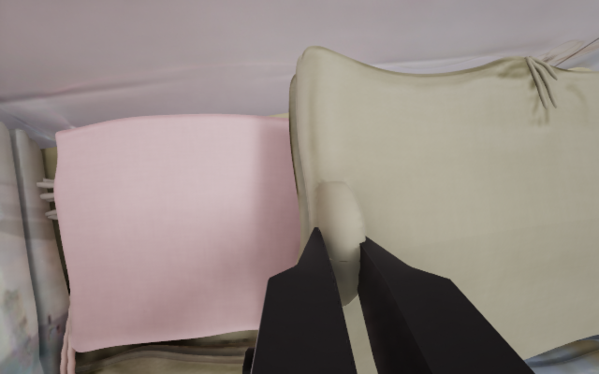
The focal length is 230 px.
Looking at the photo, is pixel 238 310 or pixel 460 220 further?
pixel 238 310

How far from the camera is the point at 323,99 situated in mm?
91

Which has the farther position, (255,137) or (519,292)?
(255,137)

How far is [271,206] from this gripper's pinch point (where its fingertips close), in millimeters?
97

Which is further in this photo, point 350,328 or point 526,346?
point 526,346

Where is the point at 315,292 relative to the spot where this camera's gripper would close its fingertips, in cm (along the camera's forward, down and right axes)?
(-4.0, 0.4, -0.8)

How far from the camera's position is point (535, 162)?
113 mm

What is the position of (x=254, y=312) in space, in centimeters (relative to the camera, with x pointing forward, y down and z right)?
(16.6, 9.1, -3.3)

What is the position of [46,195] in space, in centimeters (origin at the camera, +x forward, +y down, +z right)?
(17.7, 0.7, -19.5)

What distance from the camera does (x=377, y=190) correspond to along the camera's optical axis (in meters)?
0.087

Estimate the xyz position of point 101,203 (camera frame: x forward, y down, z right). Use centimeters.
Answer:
(15.5, 1.1, -13.4)

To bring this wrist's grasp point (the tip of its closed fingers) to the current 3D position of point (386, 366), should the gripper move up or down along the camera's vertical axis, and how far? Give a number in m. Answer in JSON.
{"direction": "down", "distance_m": 0.018}

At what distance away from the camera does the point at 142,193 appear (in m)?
0.158

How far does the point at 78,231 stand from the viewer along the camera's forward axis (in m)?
0.153

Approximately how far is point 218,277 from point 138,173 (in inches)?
3.59

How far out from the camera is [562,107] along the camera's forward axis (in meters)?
0.122

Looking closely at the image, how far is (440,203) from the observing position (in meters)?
0.097

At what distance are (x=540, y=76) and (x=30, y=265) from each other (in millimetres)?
333

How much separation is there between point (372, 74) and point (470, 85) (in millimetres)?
54

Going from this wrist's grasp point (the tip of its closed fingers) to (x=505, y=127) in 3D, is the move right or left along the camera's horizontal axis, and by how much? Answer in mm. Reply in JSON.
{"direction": "right", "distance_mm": 90}

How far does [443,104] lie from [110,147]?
7.94 inches

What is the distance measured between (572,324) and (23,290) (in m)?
0.324

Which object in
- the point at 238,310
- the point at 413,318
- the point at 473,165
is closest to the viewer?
the point at 413,318

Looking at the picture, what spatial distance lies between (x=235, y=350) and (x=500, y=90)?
23.8 cm

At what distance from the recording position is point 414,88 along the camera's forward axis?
0.104m

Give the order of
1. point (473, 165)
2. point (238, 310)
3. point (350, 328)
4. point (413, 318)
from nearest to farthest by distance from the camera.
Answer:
point (413, 318) → point (350, 328) → point (473, 165) → point (238, 310)

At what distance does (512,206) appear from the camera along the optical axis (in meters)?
0.106
